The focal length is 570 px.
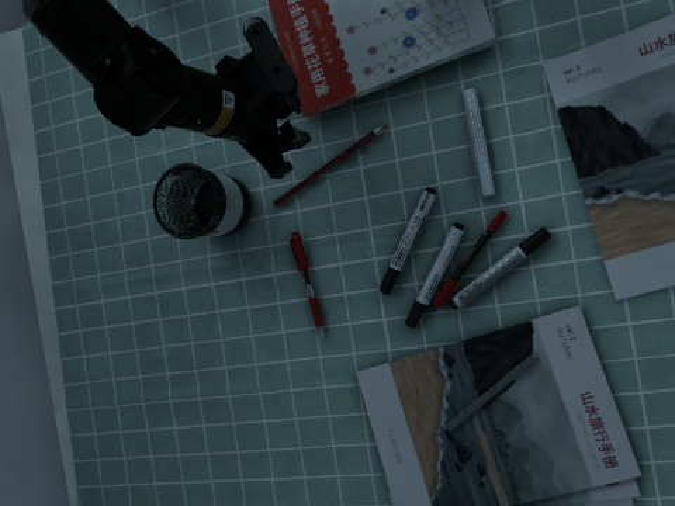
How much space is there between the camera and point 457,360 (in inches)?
26.83

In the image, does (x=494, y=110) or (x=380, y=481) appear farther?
(x=380, y=481)

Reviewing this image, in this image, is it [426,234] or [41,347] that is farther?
[41,347]

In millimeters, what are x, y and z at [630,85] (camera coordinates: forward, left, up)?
(623, -327, 187)

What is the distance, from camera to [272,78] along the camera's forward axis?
21.34 inches

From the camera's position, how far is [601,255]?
25.12 inches

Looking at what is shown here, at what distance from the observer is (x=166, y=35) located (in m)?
0.82

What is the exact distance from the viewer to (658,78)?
613mm

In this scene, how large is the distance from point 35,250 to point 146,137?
0.27 metres

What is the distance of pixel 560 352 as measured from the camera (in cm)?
64.3

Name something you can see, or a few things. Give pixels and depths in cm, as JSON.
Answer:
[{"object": "white marker", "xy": [478, 139], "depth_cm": 66.6}, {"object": "black mesh pen holder", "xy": [234, 208], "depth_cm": 73.2}, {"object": "dark red pencil", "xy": [301, 186], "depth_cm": 74.9}]

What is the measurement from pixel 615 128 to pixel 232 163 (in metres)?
0.48

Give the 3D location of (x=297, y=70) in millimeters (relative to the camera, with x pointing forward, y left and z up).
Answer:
(723, 50, 230)

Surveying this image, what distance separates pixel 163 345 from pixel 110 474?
0.721 ft

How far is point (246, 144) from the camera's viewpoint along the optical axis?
611 mm

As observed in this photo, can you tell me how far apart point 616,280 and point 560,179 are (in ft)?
0.43

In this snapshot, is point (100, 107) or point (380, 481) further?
point (380, 481)

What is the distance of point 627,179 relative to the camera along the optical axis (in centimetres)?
62.5
